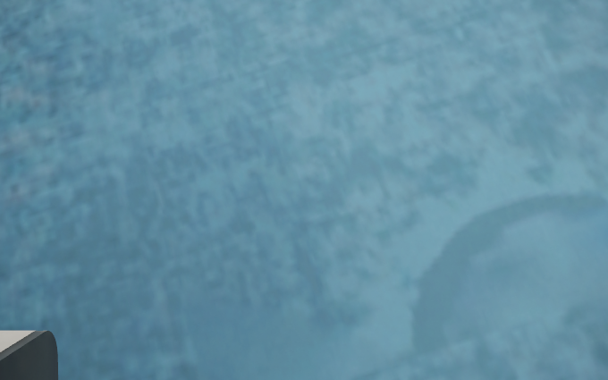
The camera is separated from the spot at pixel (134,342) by 24.6 cm.
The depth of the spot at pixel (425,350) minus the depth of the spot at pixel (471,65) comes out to -3.6 cm.
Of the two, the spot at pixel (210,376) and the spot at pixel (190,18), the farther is the spot at pixel (190,18).
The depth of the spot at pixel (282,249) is 25.3 cm.
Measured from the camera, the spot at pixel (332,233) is 25.3 cm away.
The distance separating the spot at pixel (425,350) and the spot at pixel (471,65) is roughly 10.3 cm.
